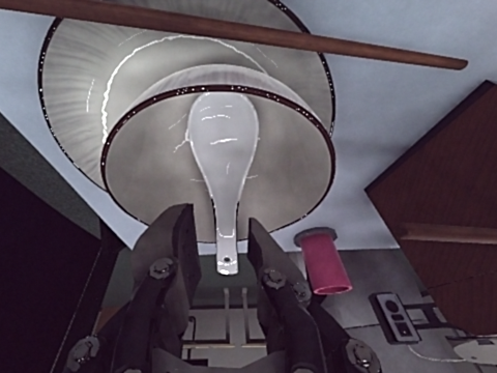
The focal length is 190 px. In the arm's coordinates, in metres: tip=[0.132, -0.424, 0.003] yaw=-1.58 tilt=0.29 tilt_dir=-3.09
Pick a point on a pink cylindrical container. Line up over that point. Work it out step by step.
Pink cylindrical container: pixel (319, 245)
Spot straight below the gripper: (223, 201)
Error right in the image ~ 0.129 m
Error up in the image ~ -0.154 m
Image right, in the arm's axes = (cos(yaw), sin(yaw)) = (cos(-1.58), sin(-1.58)) = (-0.009, -1.000)
Image up, in the arm's axes = (-sin(yaw), cos(yaw)) = (1.000, -0.009)
Move = error right * image right + error up * image up = 0.129 * (-0.009, -1.000) + (-0.154) * (1.000, -0.009) = (-0.155, -0.128) m
Goal = tip + move = (0.132, -0.424) + (-0.155, -0.128) = (-0.023, -0.552) m
Length of the move = sqrt((-0.155)**2 + (-0.128)**2) = 0.201 m
Lined up before the move (within 0.02 m)? 0.201 >= 0.02, so no
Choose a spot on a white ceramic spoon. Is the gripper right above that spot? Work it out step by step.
White ceramic spoon: pixel (230, 130)
Spot straight below the gripper: (223, 201)
Error right in the image ~ 0.007 m
Error up in the image ~ 0.039 m
Image right, in the arm's axes = (cos(yaw), sin(yaw)) = (cos(-1.58), sin(-1.58)) = (-0.009, -1.000)
Image up, in the arm's axes = (-sin(yaw), cos(yaw)) = (1.000, -0.009)
Move = error right * image right + error up * image up = 0.007 * (-0.009, -1.000) + 0.039 * (1.000, -0.009) = (0.039, -0.007) m
Goal = tip + move = (0.132, -0.424) + (0.039, -0.007) = (0.171, -0.431) m
Length of the move = sqrt(0.039**2 + (-0.007)**2) = 0.040 m
Lined up (within 0.02 m)? 0.040 >= 0.02, so no
